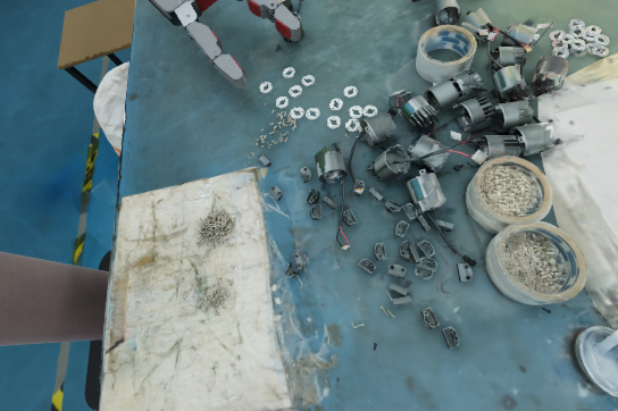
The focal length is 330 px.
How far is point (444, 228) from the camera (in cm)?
47.2
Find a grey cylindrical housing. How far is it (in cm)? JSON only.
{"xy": [390, 158], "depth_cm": 50.5}
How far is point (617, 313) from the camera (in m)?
0.40
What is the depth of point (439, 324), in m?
0.42
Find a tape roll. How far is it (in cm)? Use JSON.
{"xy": [476, 192], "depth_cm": 44.3}
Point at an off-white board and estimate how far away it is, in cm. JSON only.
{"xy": [242, 343], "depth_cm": 45.0}
